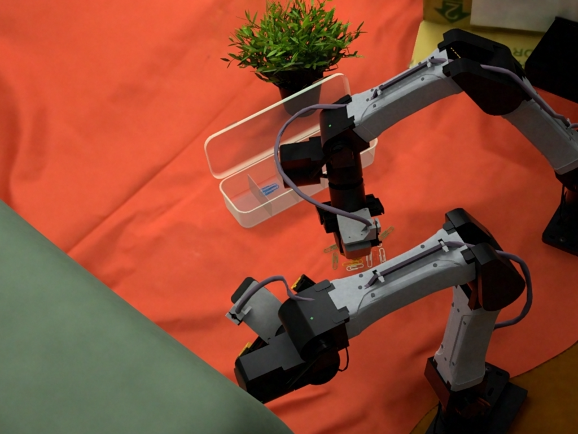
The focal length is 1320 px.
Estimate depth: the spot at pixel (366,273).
1.62 m
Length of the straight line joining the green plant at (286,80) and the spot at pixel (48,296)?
1.01 m
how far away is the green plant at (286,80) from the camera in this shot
2.36 m
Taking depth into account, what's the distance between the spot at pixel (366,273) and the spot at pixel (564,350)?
0.58 m
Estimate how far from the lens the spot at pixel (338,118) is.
2.01 m
